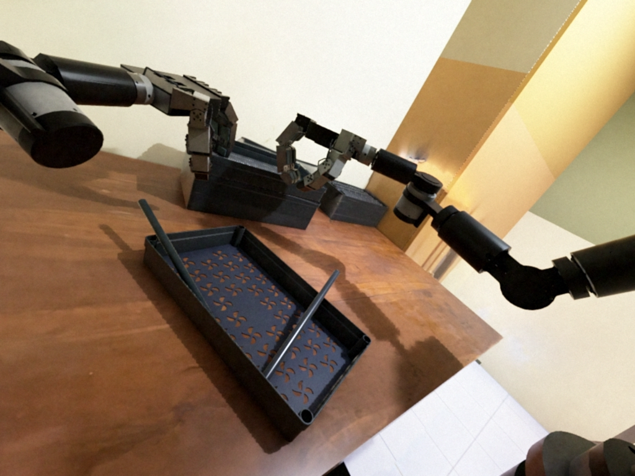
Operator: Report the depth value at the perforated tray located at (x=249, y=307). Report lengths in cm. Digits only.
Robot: 43.5
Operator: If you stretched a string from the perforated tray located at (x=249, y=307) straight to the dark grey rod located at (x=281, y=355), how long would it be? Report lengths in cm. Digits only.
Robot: 11.0
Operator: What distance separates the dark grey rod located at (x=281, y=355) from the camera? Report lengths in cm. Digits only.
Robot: 35.8
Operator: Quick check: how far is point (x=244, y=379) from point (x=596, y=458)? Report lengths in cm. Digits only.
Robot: 30.5
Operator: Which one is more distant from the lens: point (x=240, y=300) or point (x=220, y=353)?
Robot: point (x=240, y=300)
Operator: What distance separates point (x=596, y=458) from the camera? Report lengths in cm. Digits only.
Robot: 14.9
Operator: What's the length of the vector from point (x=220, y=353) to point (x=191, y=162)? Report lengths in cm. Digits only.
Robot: 33.8
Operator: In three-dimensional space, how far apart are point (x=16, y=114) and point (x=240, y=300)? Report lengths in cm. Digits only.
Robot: 32.9
